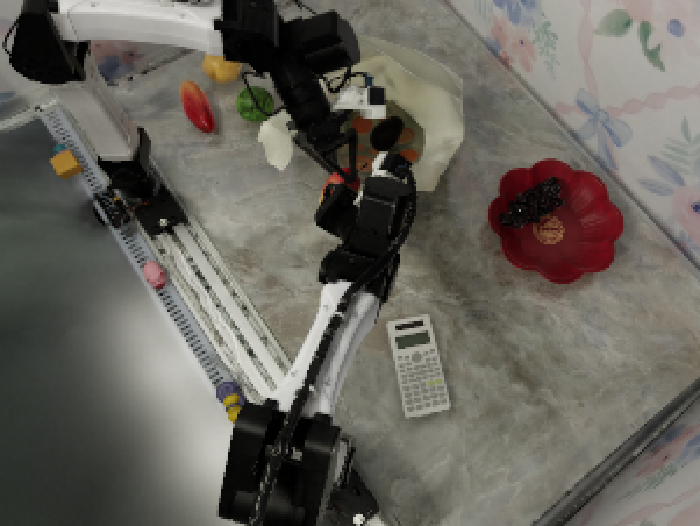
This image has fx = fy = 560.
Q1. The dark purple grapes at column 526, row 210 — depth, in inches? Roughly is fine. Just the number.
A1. 38

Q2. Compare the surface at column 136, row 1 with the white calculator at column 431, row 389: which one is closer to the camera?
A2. surface at column 136, row 1

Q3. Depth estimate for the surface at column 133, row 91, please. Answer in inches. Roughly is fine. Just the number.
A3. 47

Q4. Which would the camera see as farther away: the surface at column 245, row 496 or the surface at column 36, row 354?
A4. surface at column 36, row 354

